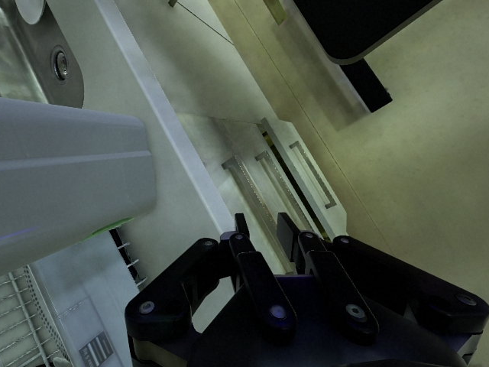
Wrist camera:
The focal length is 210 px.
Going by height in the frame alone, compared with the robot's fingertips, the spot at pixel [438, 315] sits lower.
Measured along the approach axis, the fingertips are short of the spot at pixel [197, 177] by 11.5 cm.
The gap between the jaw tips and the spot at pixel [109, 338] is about 27.3 cm.
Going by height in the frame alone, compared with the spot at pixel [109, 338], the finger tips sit higher.
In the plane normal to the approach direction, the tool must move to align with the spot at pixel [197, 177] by 6.5 cm left and 1.2 cm up.
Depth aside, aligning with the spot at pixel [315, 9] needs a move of 4.9 cm right and 17.4 cm up.
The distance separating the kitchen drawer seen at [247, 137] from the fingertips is 39.6 cm.
